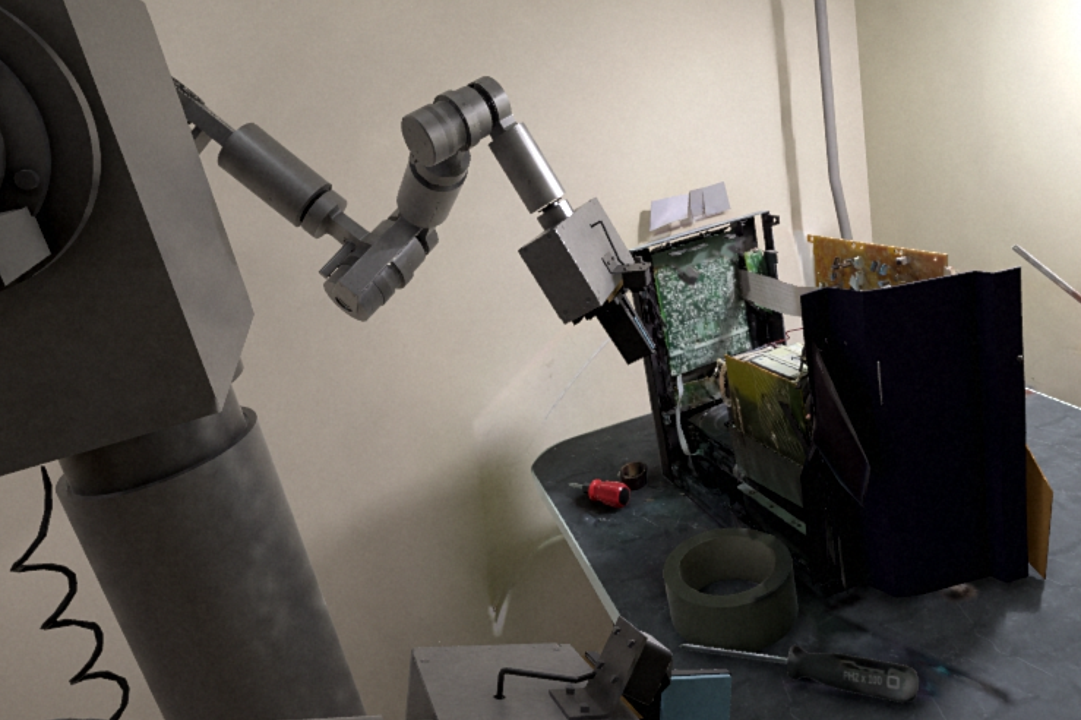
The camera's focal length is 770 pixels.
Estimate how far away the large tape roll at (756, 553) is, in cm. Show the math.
Actual span ≈ 11.4 cm
Opposite edges: (668, 598), (794, 583)
Span in the image = √((794 − 668)² + (598 − 583)²) = 127 px
Distance from the camera = focal length × actual span ÷ span in the image = 770 × 11.4 ÷ 127 = 69.1 cm
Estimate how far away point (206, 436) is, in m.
0.601
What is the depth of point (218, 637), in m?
0.615
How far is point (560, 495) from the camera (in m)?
1.008
